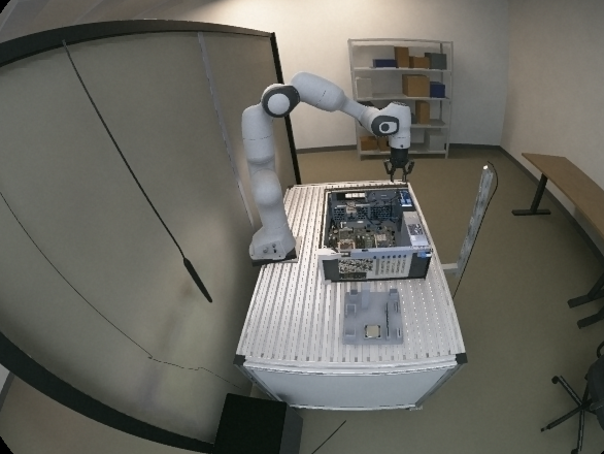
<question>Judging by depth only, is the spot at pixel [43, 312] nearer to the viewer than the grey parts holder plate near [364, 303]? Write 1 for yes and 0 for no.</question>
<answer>1</answer>
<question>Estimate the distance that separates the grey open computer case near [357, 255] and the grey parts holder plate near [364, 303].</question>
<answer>about 17.7 centimetres</answer>
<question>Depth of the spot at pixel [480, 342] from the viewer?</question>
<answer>about 135.2 centimetres</answer>
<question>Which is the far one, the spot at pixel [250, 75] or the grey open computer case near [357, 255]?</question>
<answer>the spot at pixel [250, 75]</answer>
